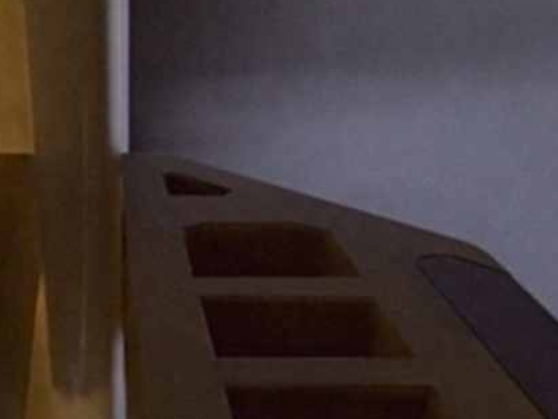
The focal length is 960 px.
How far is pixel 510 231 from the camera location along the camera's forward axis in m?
0.13

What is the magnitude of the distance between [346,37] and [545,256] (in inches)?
1.70

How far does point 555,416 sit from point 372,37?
0.214 ft

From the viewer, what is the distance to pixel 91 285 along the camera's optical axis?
3.24 inches

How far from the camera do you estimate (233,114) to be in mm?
116

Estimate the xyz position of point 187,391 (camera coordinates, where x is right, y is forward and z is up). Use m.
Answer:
(-0.005, 0.050, -0.009)

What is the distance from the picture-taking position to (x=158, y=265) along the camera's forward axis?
0.212 ft

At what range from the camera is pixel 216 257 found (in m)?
0.07

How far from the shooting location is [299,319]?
63 millimetres

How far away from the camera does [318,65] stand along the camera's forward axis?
111 mm

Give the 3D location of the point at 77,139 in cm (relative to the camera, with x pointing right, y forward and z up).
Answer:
(-1.5, 7.2, 0.5)

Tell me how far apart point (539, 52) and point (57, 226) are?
0.06 meters

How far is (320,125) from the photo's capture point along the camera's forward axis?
0.383 ft

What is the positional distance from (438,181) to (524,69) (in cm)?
1.8

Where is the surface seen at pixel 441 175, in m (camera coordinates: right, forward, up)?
(0.020, 0.122, 0.004)

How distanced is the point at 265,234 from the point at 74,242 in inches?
0.65

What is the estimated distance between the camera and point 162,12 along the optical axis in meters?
0.11
